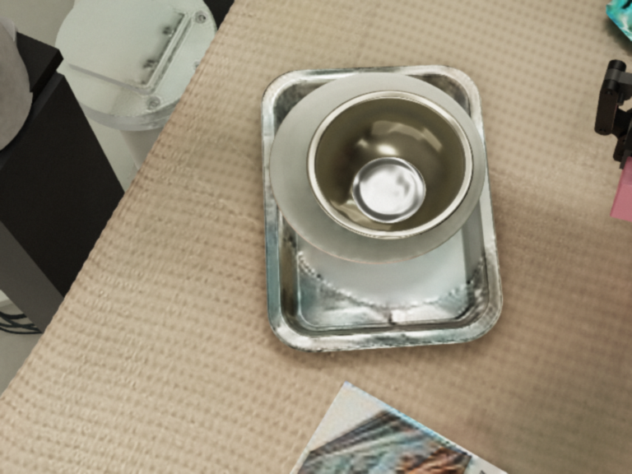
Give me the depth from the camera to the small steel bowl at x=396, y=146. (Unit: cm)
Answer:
90.3 cm
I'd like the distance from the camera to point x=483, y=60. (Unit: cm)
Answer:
94.6 cm
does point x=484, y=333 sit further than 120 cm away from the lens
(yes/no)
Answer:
No
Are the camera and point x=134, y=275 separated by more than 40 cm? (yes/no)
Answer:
Yes
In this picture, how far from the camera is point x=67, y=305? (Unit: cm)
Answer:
87.4 cm
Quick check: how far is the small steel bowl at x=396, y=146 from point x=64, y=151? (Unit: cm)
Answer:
34.2 cm
